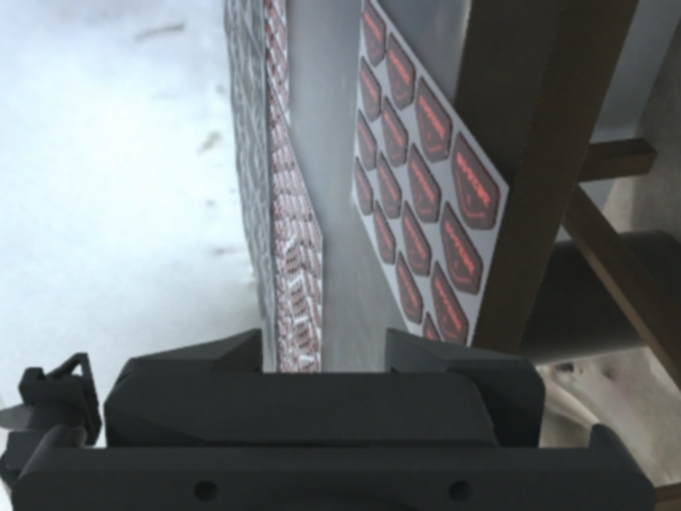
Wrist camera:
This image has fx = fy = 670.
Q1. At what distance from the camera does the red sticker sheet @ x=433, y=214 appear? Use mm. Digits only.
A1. 262

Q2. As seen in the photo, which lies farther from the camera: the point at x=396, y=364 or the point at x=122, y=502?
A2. point at x=396, y=364

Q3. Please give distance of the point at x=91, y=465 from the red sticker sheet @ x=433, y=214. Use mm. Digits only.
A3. 181

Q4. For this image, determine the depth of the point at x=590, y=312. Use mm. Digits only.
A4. 1245

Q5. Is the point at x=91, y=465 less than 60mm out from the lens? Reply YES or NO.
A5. NO

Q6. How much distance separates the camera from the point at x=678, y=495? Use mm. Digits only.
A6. 1090

